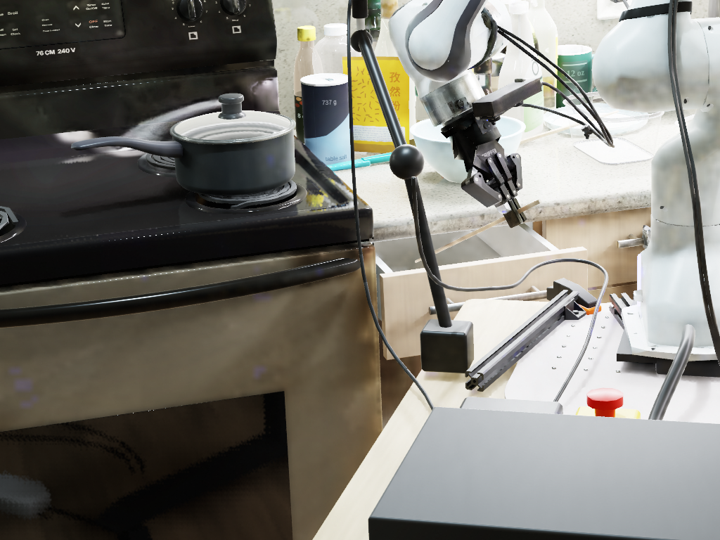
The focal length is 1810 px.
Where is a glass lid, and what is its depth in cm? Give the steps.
Position in the image: (205, 127)
Edges: (181, 121), (286, 116)
Apparent size = sqrt((286 - 181)^2 + (121 - 116)^2) = 105 px
Real size: about 16.1 cm
Depth = focal length * real size / apparent size = 1810 * 16.1 / 105 = 277.5 cm
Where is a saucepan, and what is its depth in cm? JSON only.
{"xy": [204, 164], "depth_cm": 265.6}
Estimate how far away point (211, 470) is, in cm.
264.9
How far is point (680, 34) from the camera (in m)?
2.180
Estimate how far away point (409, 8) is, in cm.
260.1
